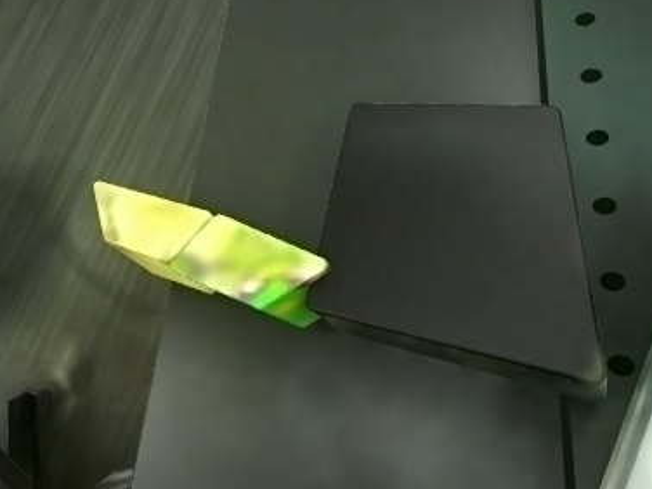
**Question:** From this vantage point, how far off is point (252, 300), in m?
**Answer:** 0.164

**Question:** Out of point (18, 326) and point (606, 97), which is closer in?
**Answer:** point (606, 97)

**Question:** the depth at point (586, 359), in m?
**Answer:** 0.138

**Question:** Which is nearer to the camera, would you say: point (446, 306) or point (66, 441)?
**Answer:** point (446, 306)

